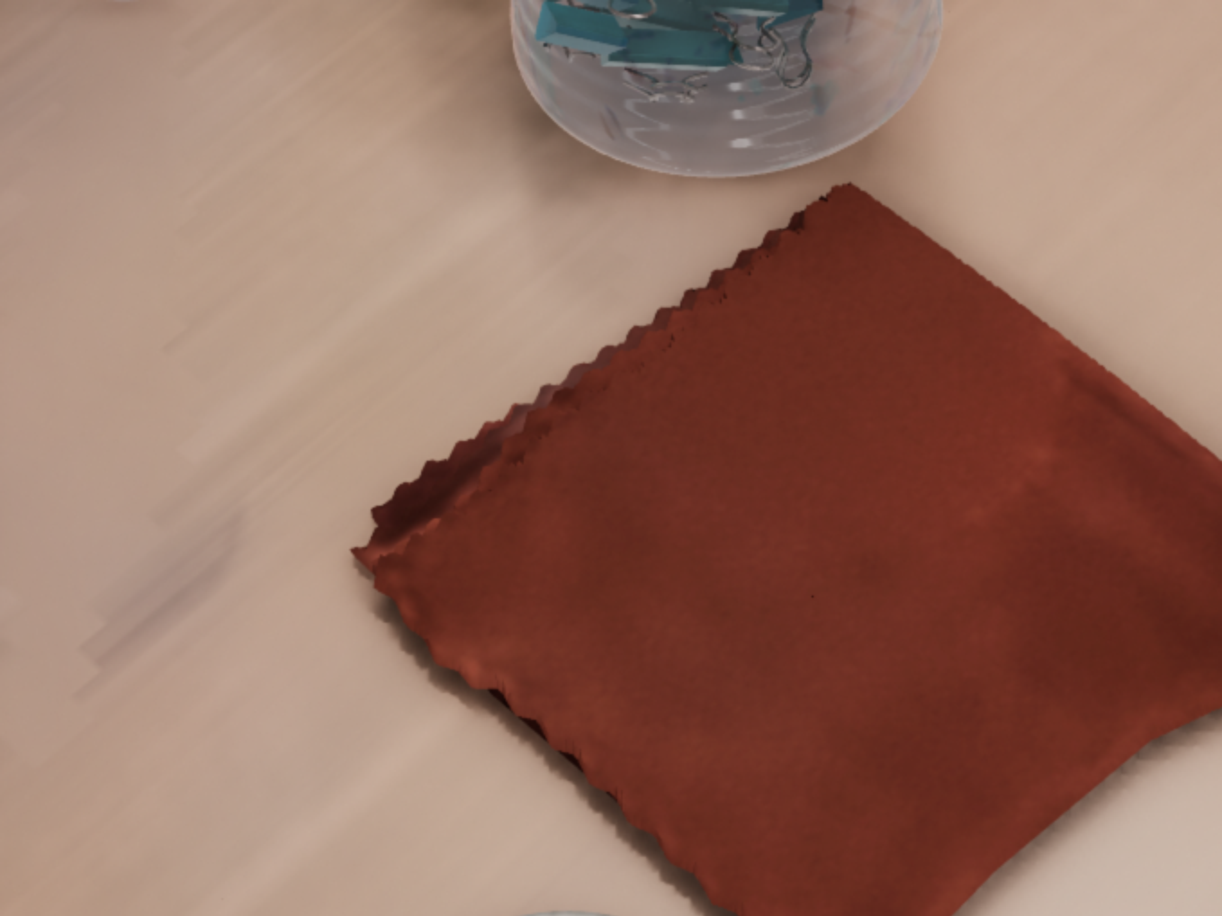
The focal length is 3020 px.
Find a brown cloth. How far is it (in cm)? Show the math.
Location: (929, 524)
Edges: (587, 780), (1106, 370)
Size in the image = sqrt((1106 - 587)^2 + (780 - 370)^2) = 661 px
Physical size: about 14.6 cm
Depth = focal length * physical size / size in the image = 3020 * 14.6 / 661 = 66.7 cm
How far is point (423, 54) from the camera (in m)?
0.732
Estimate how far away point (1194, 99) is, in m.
0.717
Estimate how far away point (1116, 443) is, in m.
0.652
